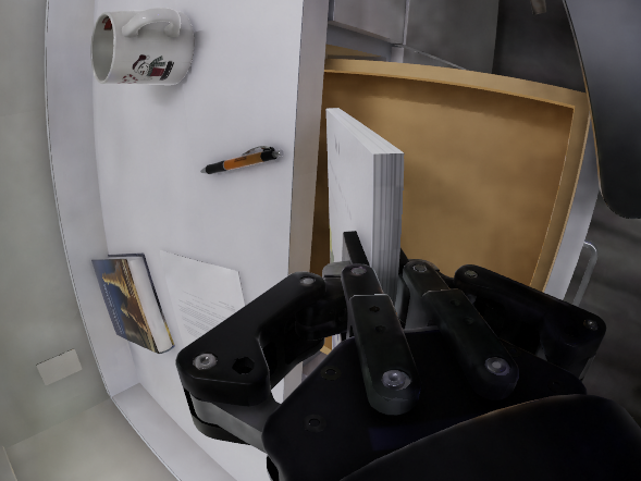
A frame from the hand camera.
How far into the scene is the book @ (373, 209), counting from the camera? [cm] 12.8 cm
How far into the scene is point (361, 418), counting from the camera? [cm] 7.3 cm
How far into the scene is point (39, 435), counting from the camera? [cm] 71.9 cm
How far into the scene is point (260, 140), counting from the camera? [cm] 36.5 cm
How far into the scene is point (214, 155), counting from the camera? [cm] 41.8 cm
